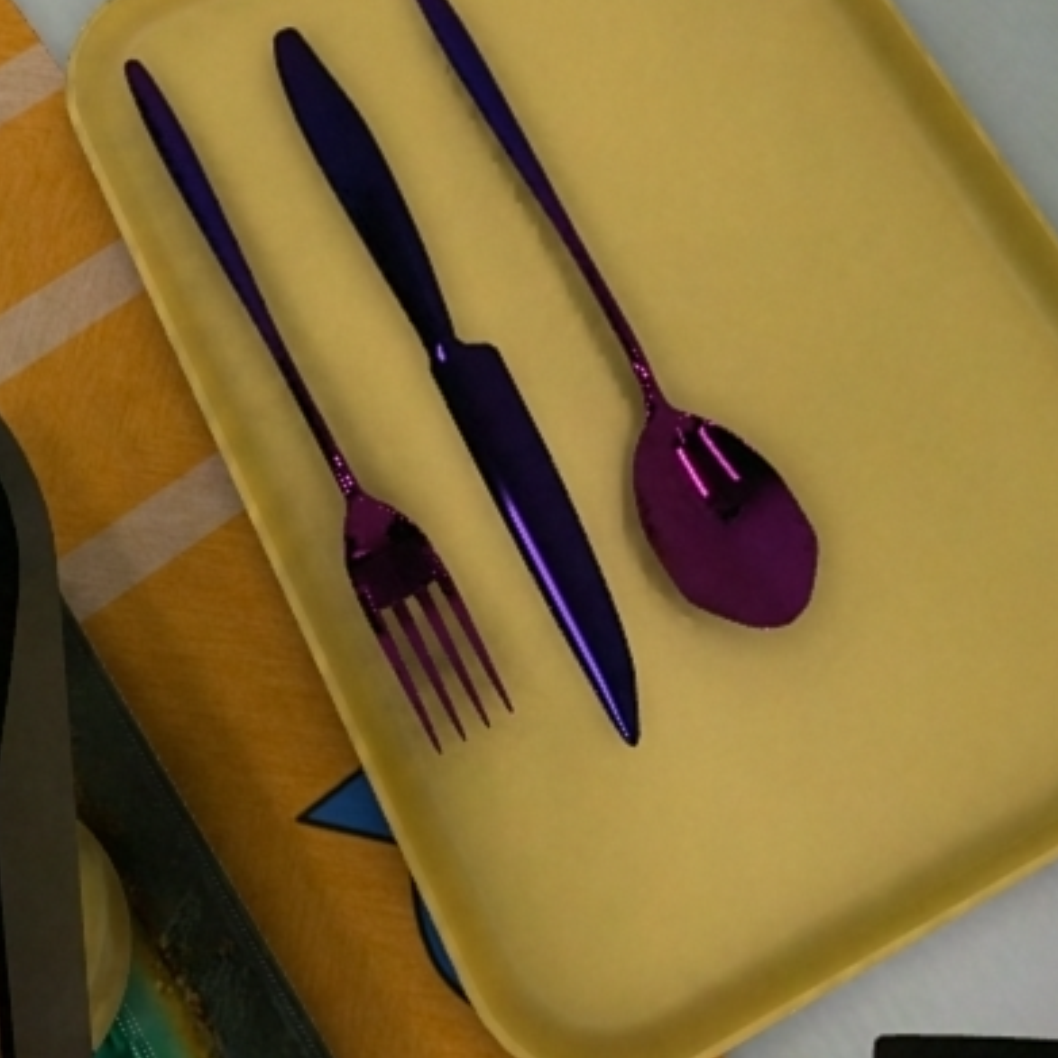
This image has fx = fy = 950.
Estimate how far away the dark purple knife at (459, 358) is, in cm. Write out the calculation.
True size ≈ 20.7 cm
Endpoints: (287, 27), (638, 700)
Apparent size = sqrt((638 - 287)^2 + (700 - 27)^2) = 759 px
Distance from the camera = focal length * true size / apparent size = 950 * 20.7 / 759 = 25.9 cm
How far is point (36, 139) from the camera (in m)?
0.275
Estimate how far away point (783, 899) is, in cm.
22.4
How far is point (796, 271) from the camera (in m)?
0.260
